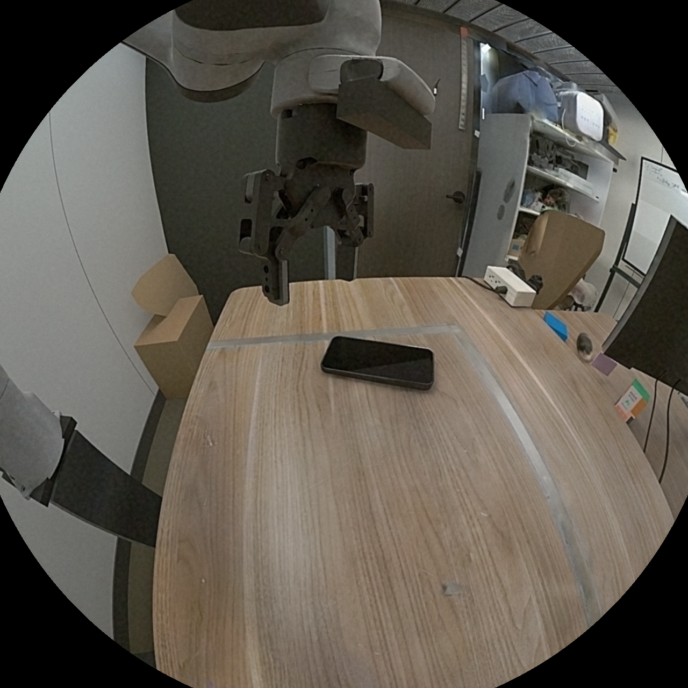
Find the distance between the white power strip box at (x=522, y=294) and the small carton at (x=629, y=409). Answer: about 0.427 metres
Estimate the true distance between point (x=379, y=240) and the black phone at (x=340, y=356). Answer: about 1.529 metres
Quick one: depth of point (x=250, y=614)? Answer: about 0.133 metres
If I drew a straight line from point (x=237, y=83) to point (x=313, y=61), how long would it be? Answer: about 0.112 metres
